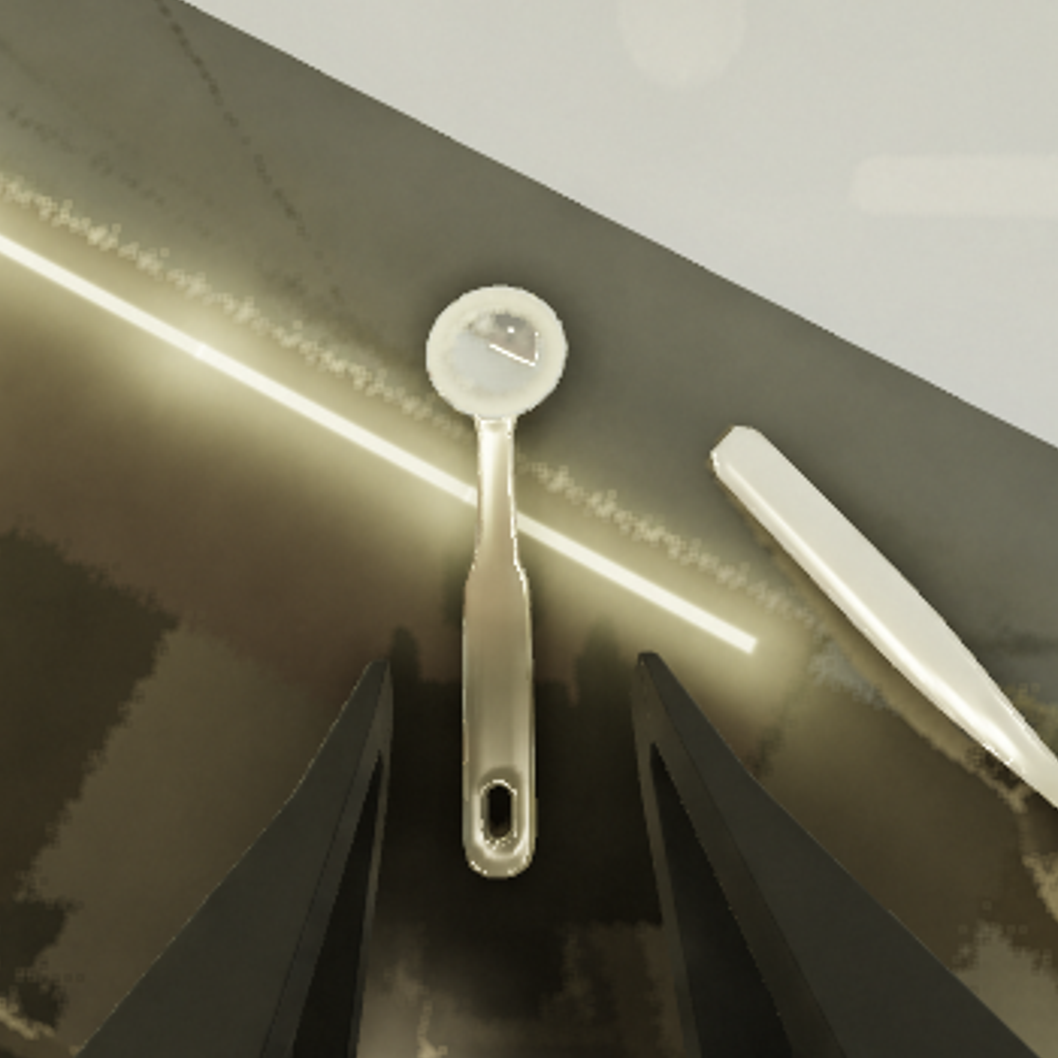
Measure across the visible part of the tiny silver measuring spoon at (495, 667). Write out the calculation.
Actual span ≈ 12.2 cm
Edges: (495, 287), (495, 875)
Apparent span = 875 − 287 = 588 px
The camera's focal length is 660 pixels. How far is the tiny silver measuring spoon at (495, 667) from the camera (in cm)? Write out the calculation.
Depth = focal length × actual span / apparent span = 660 × 12.2 / 588 = 13.7 cm
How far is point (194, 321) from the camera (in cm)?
14.8
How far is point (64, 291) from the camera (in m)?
0.149
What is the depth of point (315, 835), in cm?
8.3
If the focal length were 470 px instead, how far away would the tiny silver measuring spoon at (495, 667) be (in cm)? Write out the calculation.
Depth = focal length × actual span / apparent span = 470 × 12.2 / 588 = 9.8 cm
